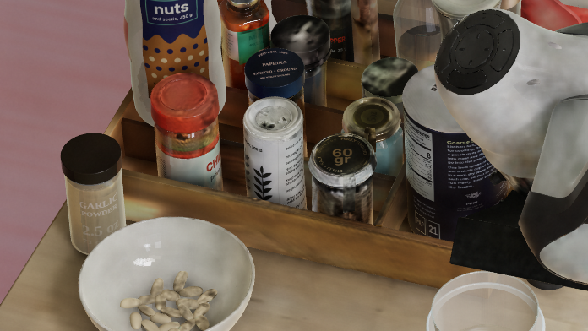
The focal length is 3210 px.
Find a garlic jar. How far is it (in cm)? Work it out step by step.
Pixel: (97, 182)
Opposite edges: (66, 196), (123, 189)
Size in the image = sqrt((123 - 66)**2 + (196 - 189)**2) = 57 px
Real size ~ 4.7 cm
Distance = focal length * real size / size in the image = 3210 * 4.7 / 57 = 264.7 cm
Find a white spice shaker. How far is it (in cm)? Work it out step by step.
Pixel: (279, 145)
Opposite edges: (244, 155), (303, 152)
Size in the image = sqrt((303 - 244)**2 + (155 - 152)**2) = 59 px
Real size ~ 4.9 cm
Distance = focal length * real size / size in the image = 3210 * 4.9 / 59 = 266.6 cm
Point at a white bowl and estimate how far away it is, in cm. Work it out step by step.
Pixel: (185, 241)
Opposite edges: (79, 273), (254, 273)
Size in the image = 254 - 79 = 175 px
Real size ~ 14.3 cm
Distance = focal length * real size / size in the image = 3210 * 14.3 / 175 = 262.3 cm
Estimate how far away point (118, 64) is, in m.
4.24
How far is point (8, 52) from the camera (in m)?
4.27
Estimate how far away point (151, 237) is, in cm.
267.2
